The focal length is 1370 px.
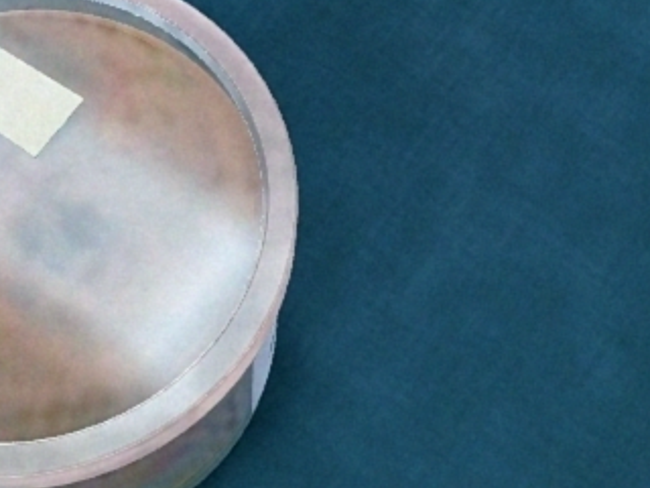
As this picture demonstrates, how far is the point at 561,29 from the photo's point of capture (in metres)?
0.29

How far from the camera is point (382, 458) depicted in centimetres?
25.5

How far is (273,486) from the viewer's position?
252 mm

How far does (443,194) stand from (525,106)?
0.088 ft

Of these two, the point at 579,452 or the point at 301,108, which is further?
the point at 301,108

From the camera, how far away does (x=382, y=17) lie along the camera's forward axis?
290 millimetres

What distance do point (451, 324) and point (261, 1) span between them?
81 millimetres

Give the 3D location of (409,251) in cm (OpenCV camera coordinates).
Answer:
(1.7, 0.1, 27.1)

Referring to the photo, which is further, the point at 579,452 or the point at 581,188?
the point at 581,188

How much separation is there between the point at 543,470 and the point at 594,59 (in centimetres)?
8.9

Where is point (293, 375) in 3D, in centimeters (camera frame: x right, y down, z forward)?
(-0.6, 2.5, 26.0)

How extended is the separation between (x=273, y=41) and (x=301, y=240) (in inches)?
1.79

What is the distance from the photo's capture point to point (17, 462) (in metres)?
0.19

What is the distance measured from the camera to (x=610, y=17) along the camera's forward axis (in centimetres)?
29.3

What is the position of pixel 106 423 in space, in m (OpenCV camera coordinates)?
(-0.030, 0.025, 0.190)

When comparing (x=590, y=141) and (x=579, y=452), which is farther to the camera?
(x=590, y=141)

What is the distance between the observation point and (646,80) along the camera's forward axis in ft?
0.94

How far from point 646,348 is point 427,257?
0.05 meters

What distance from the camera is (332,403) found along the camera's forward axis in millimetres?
258

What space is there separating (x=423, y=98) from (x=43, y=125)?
0.10 m

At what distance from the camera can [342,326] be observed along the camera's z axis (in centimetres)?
26.4
